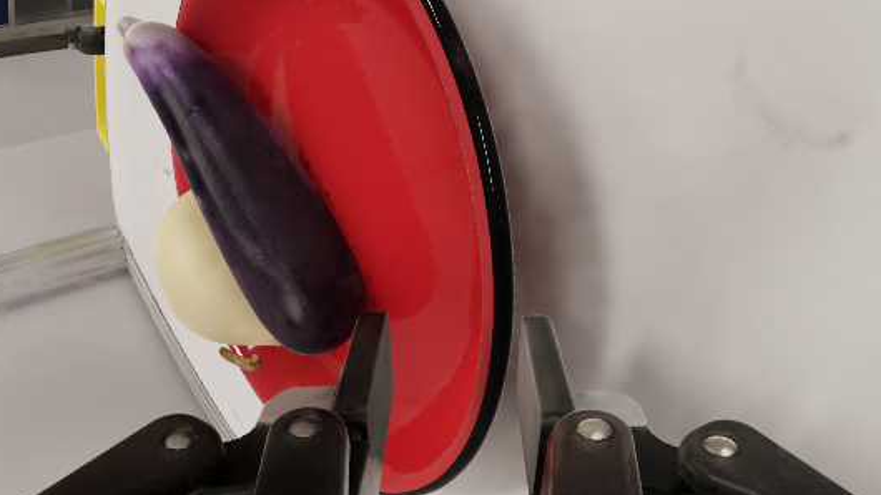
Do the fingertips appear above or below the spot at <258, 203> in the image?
In the image, the fingertips are below the spot at <258, 203>.

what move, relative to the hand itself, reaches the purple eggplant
Estimate: 0.093 m left, 0.020 m up and 0.094 m forward.

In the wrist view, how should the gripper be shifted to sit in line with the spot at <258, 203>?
It needs 0.078 m left and 0.010 m up.

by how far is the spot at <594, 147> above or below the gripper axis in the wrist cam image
Go 0.040 m up.

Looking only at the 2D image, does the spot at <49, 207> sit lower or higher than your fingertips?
The spot at <49, 207> is higher in the 2D image.

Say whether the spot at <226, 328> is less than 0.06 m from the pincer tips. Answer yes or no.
No.

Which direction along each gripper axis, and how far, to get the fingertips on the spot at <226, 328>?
Measured from the fingertips in gripper coordinates, the spot at <226, 328> lies 0.105 m left, 0.049 m down and 0.097 m forward.

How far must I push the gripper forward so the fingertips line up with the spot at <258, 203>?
Looks like 0.091 m.

